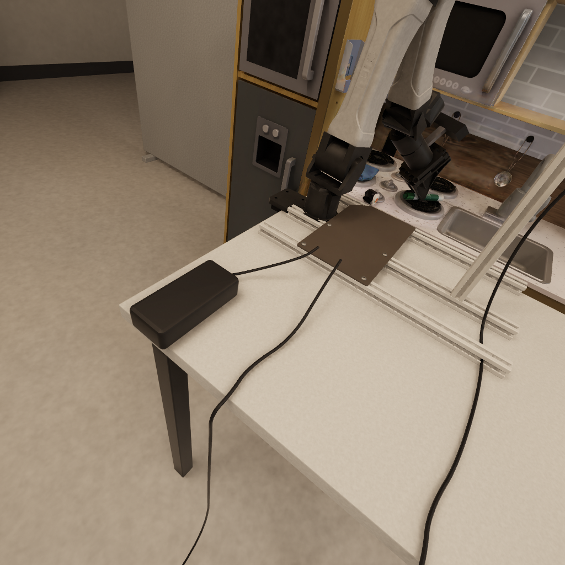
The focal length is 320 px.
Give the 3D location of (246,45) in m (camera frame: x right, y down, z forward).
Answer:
(-0.091, -0.597, 0.814)

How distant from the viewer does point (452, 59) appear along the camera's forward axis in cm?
77.4

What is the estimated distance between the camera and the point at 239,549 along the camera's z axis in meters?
0.764

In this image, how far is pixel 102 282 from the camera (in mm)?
1271

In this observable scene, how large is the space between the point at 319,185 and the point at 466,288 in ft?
0.966

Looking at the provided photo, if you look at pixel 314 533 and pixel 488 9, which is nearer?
pixel 488 9

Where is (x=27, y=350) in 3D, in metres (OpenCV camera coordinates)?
(-0.805, 0.215, 1.021)

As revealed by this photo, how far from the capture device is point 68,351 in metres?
1.042

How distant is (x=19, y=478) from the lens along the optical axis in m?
0.788

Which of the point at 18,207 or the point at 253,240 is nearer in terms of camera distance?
the point at 253,240

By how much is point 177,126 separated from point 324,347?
1767 millimetres

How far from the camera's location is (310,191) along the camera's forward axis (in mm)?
581

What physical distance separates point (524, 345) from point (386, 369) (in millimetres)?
242

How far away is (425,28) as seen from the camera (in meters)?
0.498

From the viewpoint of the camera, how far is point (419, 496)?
1.012ft

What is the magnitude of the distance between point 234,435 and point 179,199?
4.287 ft
